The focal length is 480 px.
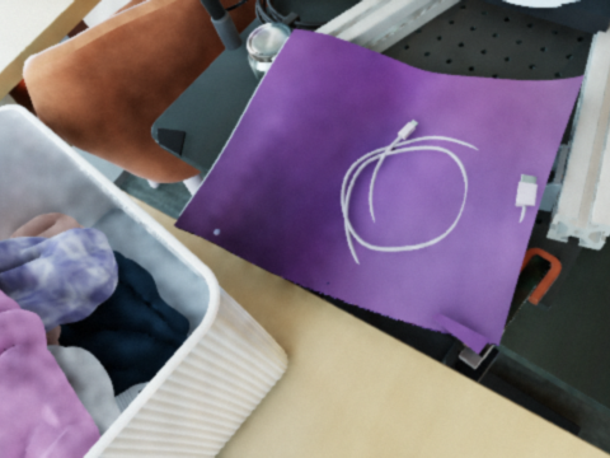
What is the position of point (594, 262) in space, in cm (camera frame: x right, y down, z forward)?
(22.9, 2.7, 36.9)

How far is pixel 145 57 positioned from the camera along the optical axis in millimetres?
692

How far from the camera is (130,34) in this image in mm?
643

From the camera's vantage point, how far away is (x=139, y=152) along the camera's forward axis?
873mm

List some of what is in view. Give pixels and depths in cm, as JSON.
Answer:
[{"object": "purple sheet", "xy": [277, 143], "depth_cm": 43.7}, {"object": "white cable", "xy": [408, 127], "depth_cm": 42.8}]

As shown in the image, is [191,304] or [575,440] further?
[191,304]

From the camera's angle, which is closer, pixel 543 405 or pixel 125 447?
pixel 125 447

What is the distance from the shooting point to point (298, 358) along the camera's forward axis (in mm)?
409

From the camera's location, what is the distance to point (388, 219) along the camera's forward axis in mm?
400

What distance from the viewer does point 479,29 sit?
495 millimetres

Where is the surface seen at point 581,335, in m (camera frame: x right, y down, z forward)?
(0.206, 0.079, 0.347)

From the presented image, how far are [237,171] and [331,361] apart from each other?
0.183m

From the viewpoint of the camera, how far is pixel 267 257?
40.9cm

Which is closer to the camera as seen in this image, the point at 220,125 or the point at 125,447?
the point at 125,447

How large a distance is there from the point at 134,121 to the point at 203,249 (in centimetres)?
39.7

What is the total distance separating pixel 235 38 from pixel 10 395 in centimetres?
44.2

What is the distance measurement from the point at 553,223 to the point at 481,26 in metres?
0.253

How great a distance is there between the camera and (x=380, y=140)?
438 millimetres
